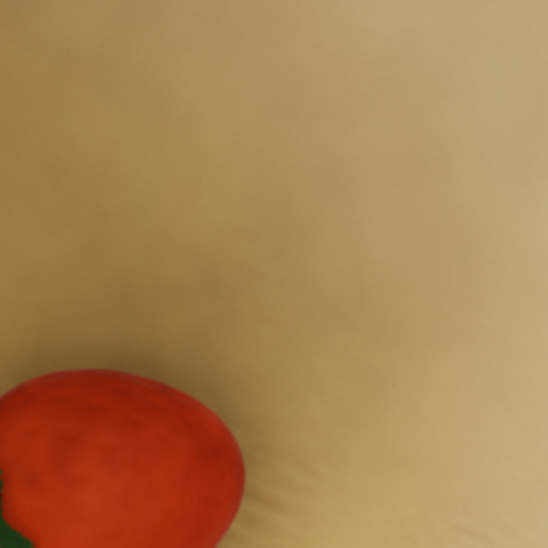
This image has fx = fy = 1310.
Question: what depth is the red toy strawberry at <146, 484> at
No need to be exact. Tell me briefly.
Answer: Approximately 0.21 m.

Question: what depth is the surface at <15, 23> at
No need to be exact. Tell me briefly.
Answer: Approximately 0.26 m.

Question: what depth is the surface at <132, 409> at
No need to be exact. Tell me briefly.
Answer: Approximately 0.22 m.

